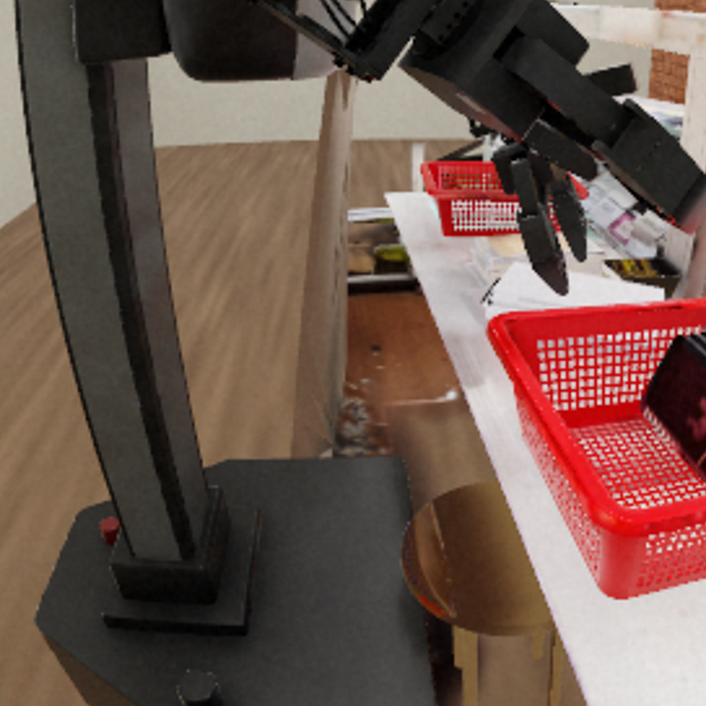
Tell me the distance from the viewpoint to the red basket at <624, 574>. 349 millimeters
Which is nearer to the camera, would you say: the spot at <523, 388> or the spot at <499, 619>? The spot at <523, 388>
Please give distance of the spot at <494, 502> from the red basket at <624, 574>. 579 millimeters
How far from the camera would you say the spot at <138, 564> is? 849 millimeters
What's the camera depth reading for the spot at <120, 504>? 803 millimeters
